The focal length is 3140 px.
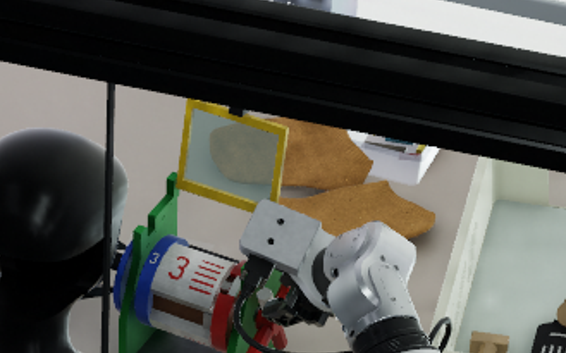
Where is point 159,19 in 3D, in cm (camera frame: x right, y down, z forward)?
(-5.9, -7.4, 149.1)

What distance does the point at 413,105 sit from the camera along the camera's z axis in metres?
1.49

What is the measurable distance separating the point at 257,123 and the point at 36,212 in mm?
513

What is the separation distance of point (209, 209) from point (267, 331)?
0.30 m

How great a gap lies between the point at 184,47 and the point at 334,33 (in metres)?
0.07

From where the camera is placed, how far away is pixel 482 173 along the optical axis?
2.94m

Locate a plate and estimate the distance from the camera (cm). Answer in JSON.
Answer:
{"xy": [203, 281], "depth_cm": 278.2}

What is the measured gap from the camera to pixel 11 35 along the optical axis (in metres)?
1.52

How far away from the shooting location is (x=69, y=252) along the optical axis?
2.30 m

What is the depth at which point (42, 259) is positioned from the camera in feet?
7.53

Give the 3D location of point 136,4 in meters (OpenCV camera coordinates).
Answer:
(-0.071, -0.083, 1.517)

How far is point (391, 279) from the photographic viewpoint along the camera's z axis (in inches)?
99.75

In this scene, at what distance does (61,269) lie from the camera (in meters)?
2.43

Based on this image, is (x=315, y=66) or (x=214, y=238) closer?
(x=315, y=66)

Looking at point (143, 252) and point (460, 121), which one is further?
point (143, 252)

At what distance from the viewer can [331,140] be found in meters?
3.08

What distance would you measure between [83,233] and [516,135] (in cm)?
86.6
